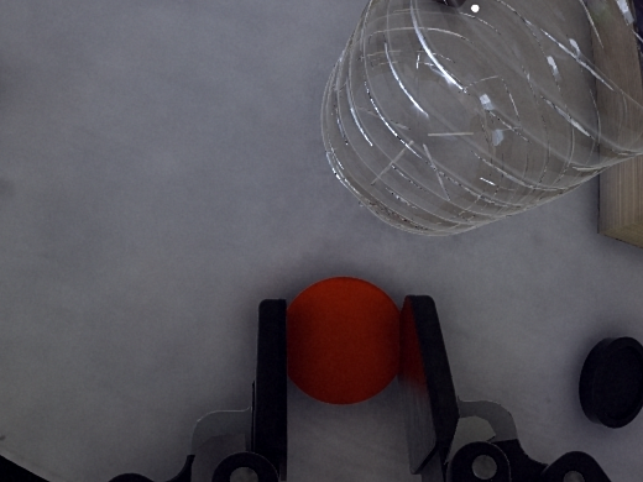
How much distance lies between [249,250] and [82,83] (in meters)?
0.070

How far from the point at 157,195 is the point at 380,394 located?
0.082m

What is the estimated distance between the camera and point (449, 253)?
141 millimetres

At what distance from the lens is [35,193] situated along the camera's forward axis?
117 mm

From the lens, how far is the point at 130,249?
122mm

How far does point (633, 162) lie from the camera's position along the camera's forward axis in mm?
139

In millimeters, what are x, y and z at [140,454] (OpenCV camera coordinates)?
(-47, 57, 114)

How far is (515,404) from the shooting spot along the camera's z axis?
14.0 centimetres

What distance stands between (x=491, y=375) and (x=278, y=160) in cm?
9.0

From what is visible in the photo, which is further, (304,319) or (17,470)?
(17,470)

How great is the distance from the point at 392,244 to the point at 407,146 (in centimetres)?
5.2

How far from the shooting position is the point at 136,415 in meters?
0.116

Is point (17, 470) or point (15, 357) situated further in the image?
point (17, 470)

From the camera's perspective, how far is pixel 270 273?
0.129 meters

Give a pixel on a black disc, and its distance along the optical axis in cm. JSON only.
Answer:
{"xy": [617, 397], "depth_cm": 14.3}

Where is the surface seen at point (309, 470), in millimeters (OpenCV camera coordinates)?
(-2, 63, 123)

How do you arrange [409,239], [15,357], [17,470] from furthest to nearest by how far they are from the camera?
1. [17,470]
2. [409,239]
3. [15,357]

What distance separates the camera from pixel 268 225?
0.429ft
